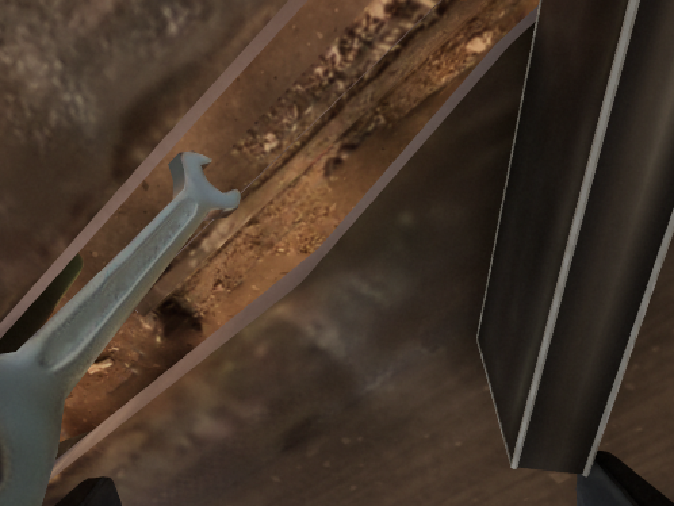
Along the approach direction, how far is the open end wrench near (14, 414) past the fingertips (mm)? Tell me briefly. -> About 44 millimeters along the axis.
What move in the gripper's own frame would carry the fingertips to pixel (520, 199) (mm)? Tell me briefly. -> 35 millimeters right, 50 millimeters up and 24 millimeters forward, gripper frame.
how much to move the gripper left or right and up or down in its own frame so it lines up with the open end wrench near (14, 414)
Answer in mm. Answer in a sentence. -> To line the gripper up with the open end wrench near (14, 414) in its own frame, it should move 98 millimeters left and 27 millimeters down.
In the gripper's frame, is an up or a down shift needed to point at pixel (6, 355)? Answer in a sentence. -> In gripper coordinates, the vertical direction toward pixel (6, 355) is down.
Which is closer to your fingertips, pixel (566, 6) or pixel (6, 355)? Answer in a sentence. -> It's pixel (566, 6) that's closer.
